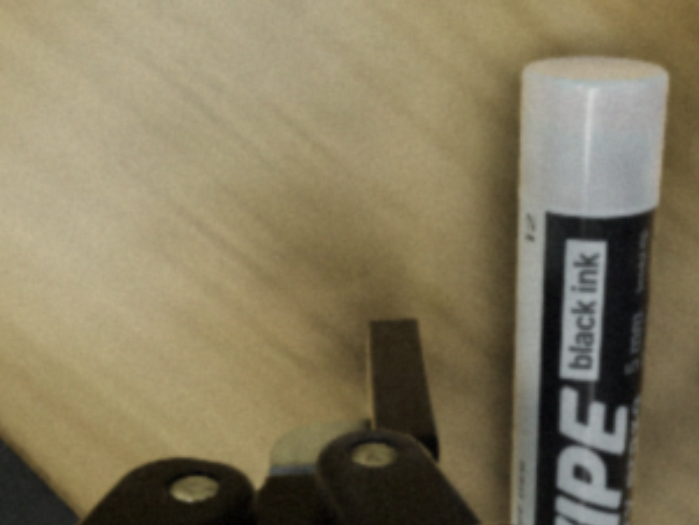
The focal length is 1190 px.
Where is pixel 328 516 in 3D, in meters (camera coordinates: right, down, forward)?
(-0.002, 0.026, 0.123)

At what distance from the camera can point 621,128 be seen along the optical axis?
0.14 meters

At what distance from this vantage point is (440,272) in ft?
0.56

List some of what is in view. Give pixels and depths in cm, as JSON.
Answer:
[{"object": "marker", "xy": [602, 282], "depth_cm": 15.2}]

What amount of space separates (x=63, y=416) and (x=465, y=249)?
0.214 feet

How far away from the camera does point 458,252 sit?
0.17m

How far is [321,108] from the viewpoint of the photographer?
164 mm

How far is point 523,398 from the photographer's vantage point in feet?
0.54

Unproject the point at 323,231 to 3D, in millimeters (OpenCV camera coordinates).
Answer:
(-4, -5, 170)

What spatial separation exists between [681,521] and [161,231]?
9.0 centimetres

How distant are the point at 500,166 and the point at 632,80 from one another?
2.7 cm

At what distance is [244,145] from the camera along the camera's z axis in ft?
0.55

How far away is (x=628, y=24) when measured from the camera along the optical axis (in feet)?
0.52

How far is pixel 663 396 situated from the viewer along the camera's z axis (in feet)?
0.58
